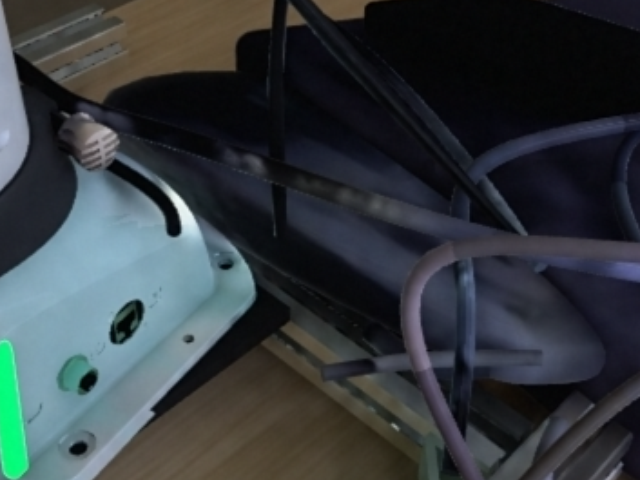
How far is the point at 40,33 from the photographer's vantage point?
2.510 feet

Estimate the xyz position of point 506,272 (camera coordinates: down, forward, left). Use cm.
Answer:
(1.6, 52.0, -9.3)

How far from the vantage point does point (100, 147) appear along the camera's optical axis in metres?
0.449

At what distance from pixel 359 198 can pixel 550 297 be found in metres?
0.127

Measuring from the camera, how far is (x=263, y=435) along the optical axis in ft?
1.832

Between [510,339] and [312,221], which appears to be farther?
[312,221]

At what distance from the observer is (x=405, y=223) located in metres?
0.444

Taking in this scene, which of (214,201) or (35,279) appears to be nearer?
(35,279)

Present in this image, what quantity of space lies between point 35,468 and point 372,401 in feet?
0.586

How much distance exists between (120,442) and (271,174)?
0.487 feet

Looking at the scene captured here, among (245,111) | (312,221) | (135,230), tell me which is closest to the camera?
(135,230)

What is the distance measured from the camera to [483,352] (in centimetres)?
50.1

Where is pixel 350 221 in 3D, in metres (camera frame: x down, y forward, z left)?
(-0.009, 0.545, -0.016)

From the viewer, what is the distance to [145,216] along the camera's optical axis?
496 millimetres

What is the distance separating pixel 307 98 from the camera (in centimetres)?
61.9

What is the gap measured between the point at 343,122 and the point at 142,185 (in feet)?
0.512

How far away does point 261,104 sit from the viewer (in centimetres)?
61.4
